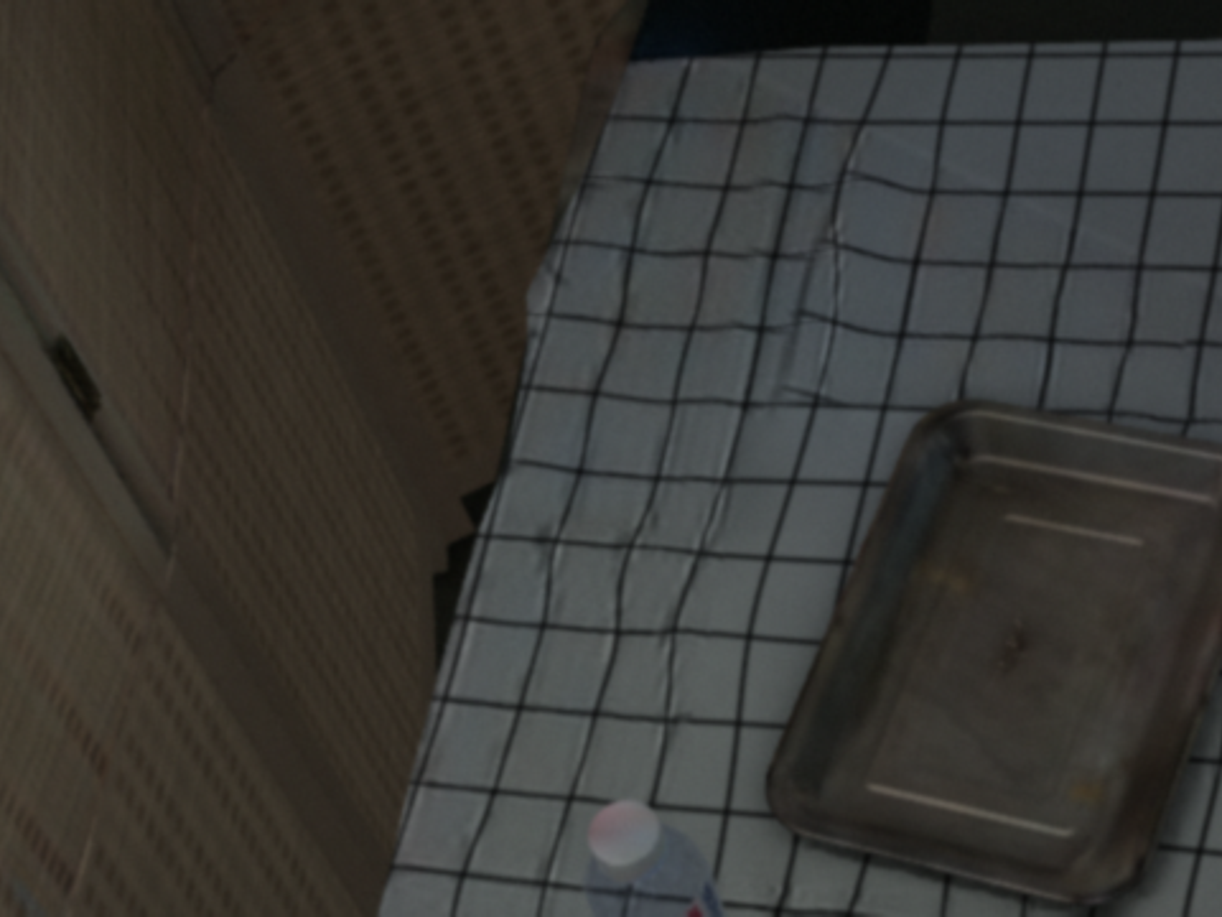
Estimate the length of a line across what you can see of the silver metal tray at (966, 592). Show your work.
Actual size ≈ 18.5 cm
Edge pixels: (848, 581), (1206, 707)
Size in the image = sqrt((1206 - 848)^2 + (707 - 581)^2) = 380 px
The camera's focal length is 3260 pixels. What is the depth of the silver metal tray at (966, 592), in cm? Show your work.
Depth = focal length * actual size / size in the image = 3260 * 18.5 / 380 = 158.7 cm
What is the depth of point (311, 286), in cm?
233.9
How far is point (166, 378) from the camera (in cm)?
194.3
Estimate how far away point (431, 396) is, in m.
2.491
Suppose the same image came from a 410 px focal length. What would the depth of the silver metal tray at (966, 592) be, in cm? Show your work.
Depth = focal length * actual size / size in the image = 410 * 18.5 / 380 = 20.0 cm
